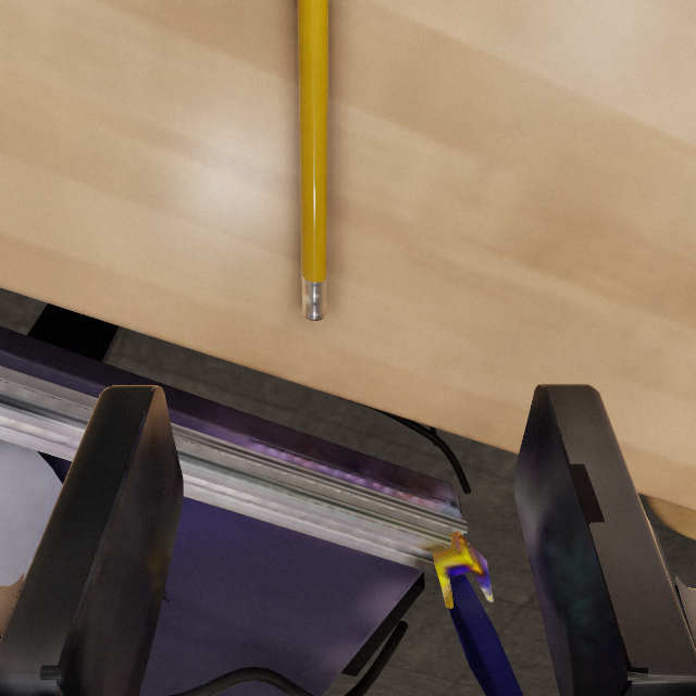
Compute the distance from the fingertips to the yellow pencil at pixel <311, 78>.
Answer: 0.13 meters
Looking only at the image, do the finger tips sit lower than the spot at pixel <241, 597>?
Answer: no
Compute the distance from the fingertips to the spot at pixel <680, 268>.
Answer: 0.18 meters
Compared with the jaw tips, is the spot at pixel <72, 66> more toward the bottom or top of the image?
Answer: top
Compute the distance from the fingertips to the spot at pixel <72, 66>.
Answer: 0.15 meters
